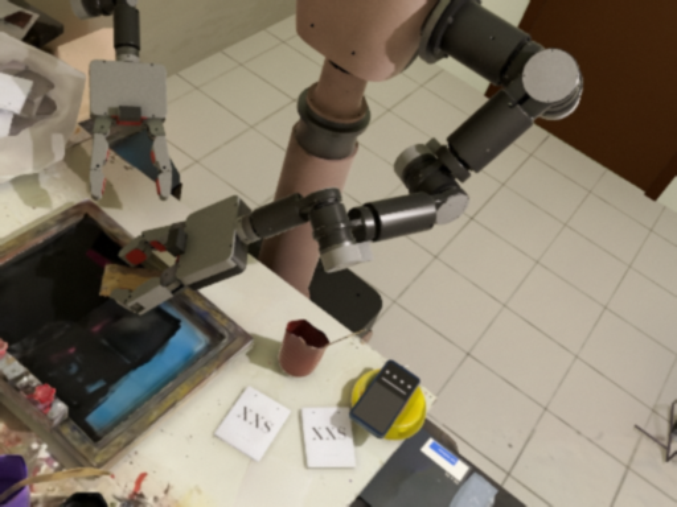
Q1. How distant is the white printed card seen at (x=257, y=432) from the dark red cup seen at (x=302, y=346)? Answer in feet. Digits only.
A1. 0.5

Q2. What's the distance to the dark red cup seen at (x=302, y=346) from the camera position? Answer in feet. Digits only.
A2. 4.3

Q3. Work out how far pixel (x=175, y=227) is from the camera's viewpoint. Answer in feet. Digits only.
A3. 4.2

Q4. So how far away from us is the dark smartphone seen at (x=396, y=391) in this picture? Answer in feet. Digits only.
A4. 4.4

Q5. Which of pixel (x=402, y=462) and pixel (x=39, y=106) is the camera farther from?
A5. pixel (x=39, y=106)

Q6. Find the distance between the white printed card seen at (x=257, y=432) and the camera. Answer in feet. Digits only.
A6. 4.2

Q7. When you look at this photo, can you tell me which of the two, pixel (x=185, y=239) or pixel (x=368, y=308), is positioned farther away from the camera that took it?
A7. pixel (x=368, y=308)

